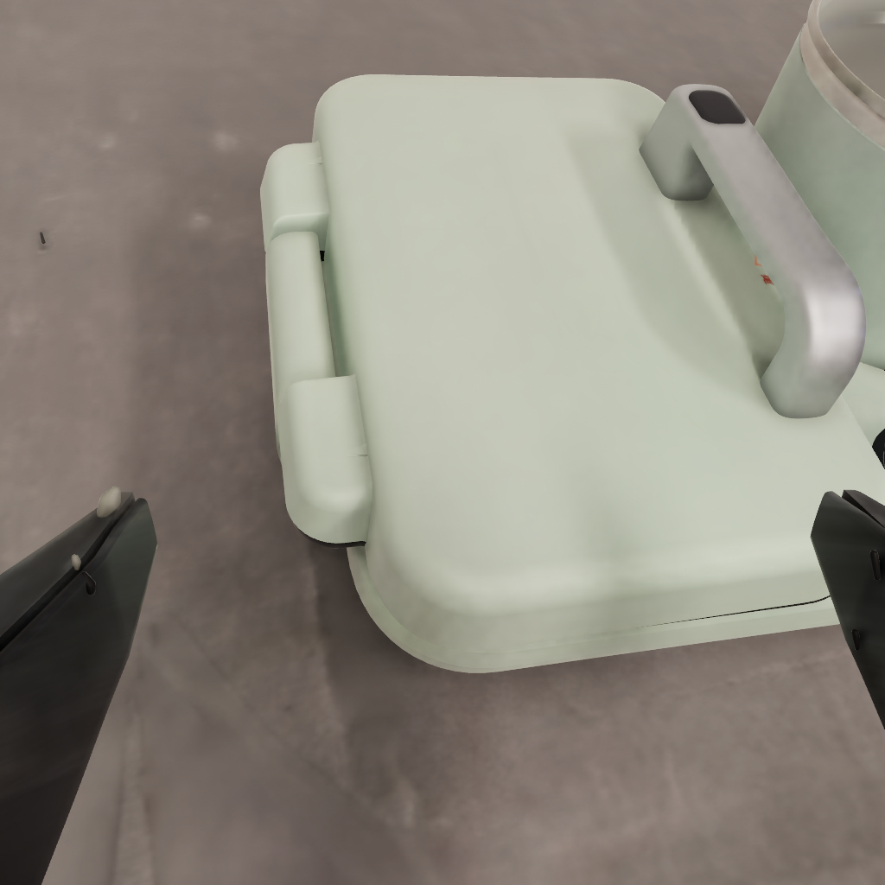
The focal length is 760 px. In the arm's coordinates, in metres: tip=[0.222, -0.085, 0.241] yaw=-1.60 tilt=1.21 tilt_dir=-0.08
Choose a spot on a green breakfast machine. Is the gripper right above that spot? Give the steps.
Green breakfast machine: at (506, 336)
Going straight down, the gripper lands at: (389, 790)
Gap right in the picture: about 0.026 m
Gap up in the picture: about 0.125 m
Picture right, in the arm's axes = (cos(yaw), sin(yaw)) = (cos(-1.60), sin(-1.60)) = (-0.029, -1.000)
Picture up, in the arm's axes = (-sin(yaw), cos(yaw)) = (1.000, -0.029)
Move = gap right * picture right + gap up * picture up = 0.026 * (-0.029, -1.000) + 0.125 * (1.000, -0.029) = (0.124, -0.030) m
Goal = tip + move = (0.222, -0.085) + (0.124, -0.030) = (0.346, -0.115) m
Length of the move = sqrt(0.124^2 + (-0.030)^2) = 0.128 m
Lined up (within 0.02 m)? 0.128 >= 0.02, so no
